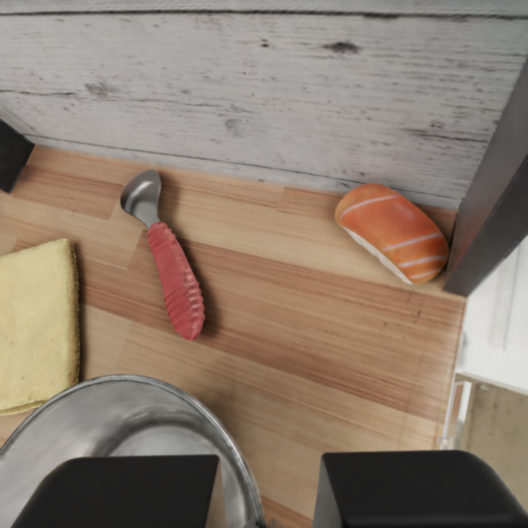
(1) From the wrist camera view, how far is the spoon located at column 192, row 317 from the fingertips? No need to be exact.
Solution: 11 centimeters
